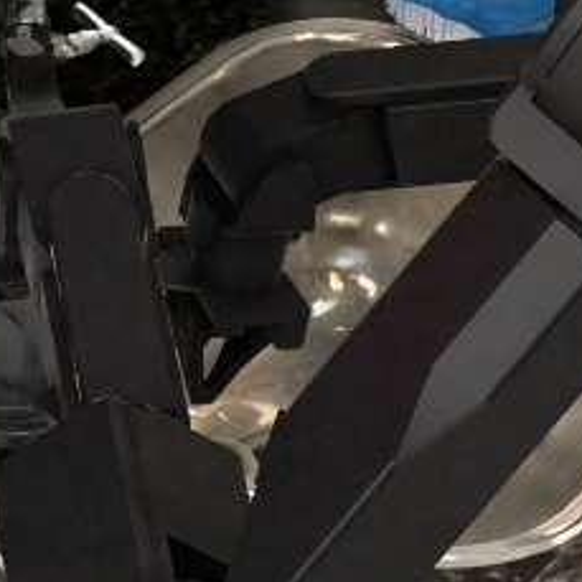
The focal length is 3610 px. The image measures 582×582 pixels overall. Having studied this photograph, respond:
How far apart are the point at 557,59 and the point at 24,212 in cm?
35.0

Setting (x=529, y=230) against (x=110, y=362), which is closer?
(x=529, y=230)

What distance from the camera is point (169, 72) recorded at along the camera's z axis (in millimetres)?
2373

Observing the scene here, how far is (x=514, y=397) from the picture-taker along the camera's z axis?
1.573m

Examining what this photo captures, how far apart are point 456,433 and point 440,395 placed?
0.018 meters

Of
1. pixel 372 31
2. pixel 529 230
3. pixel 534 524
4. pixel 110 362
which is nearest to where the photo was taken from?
pixel 529 230

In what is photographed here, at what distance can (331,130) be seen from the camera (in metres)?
2.155

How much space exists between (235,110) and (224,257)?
9.0 centimetres

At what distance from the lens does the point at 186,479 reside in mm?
1666

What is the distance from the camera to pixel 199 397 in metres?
2.269

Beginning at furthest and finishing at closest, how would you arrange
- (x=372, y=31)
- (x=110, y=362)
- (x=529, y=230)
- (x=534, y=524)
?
(x=372, y=31), (x=534, y=524), (x=110, y=362), (x=529, y=230)

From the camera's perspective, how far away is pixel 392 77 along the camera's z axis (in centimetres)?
215.5

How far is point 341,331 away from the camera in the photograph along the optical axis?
2.472 meters

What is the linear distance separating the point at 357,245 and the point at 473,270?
930mm

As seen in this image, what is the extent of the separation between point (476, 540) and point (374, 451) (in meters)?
0.588

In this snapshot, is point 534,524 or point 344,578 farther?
point 534,524

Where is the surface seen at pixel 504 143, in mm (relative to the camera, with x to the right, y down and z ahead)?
(93, -64, 1569)

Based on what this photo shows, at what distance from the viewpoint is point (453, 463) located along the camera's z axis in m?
1.577

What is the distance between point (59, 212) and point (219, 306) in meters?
0.434

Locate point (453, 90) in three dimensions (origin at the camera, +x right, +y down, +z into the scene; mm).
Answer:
(96, -119, 2145)

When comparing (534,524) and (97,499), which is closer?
(97,499)

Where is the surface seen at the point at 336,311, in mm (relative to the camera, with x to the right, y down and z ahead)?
(32, 14, 2490)

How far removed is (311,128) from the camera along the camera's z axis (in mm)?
2151
